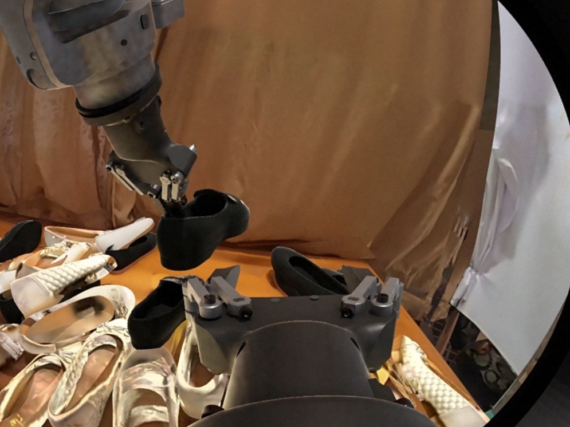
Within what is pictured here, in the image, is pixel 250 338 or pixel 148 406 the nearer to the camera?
pixel 250 338

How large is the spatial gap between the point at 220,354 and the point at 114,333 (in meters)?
0.36

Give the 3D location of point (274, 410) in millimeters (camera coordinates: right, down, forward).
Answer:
(-2, 33, 39)

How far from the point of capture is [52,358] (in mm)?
279

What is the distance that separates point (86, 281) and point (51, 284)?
0.07m

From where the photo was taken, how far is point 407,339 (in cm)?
42.2

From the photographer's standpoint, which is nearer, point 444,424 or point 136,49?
point 136,49

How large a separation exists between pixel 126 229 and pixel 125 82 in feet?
1.95

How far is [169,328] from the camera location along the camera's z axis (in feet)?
1.20

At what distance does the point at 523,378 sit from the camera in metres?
0.32

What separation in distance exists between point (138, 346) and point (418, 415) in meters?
0.39

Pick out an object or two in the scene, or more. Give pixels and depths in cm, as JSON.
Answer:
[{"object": "black loafer", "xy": [227, 216], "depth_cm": 37.0}, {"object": "cream flat", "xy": [89, 307], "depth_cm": 37.5}, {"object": "white quilted flat", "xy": [54, 287], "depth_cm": 31.7}]

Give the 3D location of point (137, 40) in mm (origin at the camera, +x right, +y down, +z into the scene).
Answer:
(-86, -101, 127)

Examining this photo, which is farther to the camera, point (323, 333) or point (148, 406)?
point (148, 406)

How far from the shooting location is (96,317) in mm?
379

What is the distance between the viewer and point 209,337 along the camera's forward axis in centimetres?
10.6

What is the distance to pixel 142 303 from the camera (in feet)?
1.23

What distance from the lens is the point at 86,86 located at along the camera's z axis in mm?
132
